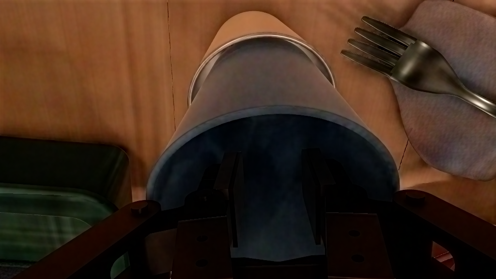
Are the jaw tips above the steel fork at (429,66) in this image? No.
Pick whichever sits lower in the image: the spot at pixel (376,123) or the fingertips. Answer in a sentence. The fingertips are lower in the image.
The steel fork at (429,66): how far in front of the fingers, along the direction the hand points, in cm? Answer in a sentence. Along the tool axis, the steel fork at (429,66) sits beyond the tool tip by 7.8 centimetres.
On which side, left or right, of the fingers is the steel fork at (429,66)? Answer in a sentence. Relative to my fingers, the steel fork at (429,66) is on my right.
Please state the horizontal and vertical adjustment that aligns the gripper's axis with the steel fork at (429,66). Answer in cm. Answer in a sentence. The alignment correction needed for the steel fork at (429,66) in the gripper frame is 8.8 centimetres to the right and 3.3 centimetres up.
